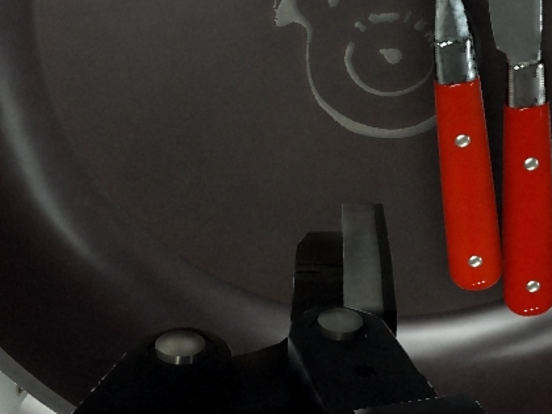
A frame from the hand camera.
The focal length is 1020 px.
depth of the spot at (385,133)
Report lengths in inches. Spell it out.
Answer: thirteen inches
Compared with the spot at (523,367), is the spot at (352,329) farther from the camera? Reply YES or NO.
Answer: NO
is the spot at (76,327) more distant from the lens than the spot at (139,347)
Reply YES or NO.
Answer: YES
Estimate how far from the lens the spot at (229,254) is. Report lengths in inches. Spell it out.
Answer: fifteen inches
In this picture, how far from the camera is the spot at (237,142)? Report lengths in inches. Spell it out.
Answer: fourteen inches
